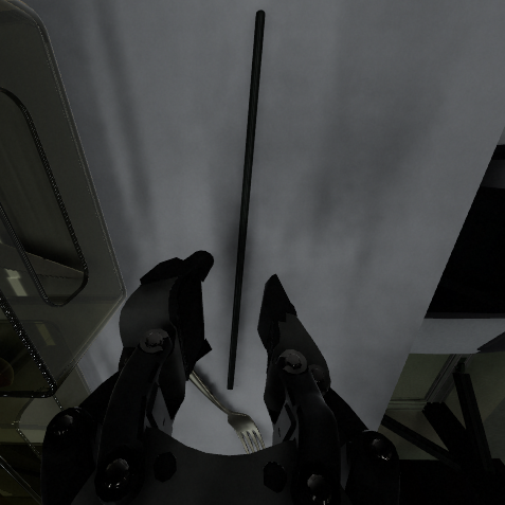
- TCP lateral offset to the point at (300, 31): Right 0.9 inches
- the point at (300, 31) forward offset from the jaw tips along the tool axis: 2.0 inches
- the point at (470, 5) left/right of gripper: Right
